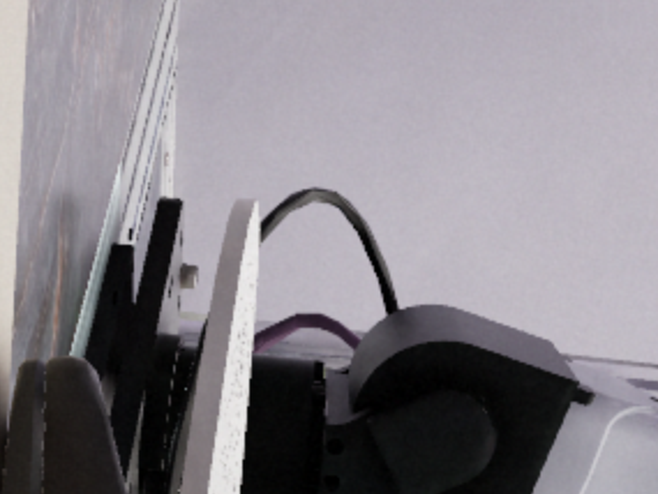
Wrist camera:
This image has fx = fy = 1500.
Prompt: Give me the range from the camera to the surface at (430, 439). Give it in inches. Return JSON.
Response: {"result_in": 19.9}

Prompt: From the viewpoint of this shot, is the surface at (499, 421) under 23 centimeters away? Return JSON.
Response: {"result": false}

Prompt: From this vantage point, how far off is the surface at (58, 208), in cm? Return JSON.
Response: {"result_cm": 45.8}

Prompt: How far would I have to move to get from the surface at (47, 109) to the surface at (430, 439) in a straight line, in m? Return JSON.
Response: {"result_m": 0.174}

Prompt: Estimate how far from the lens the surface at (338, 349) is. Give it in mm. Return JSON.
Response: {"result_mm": 974}

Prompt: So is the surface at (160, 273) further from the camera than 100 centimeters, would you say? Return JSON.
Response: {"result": false}

